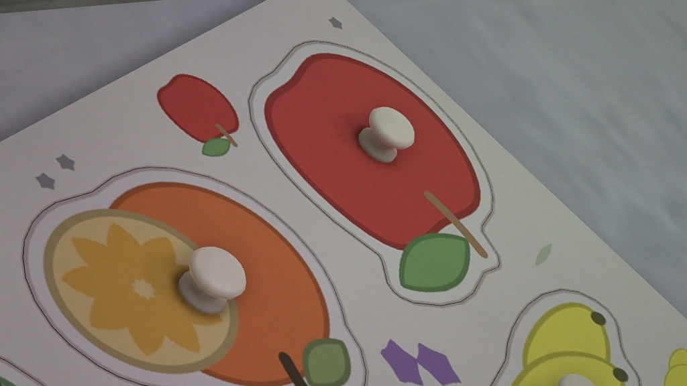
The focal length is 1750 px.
Is the surface at (23, 237) less than 20 in out from the lens? True or false? true
Is the orange fruit peg at (160, 305) less than 8 in out from the lens? True or false? false
Is the apple peg at (327, 143) less than 30 in out from the lens? True or false? true
Is the fruit peg puzzle board at (416, 346) less than 30 in out from the lens? True or false? true
Is the surface at (529, 155) less than 10 in out from the lens? True or false? false
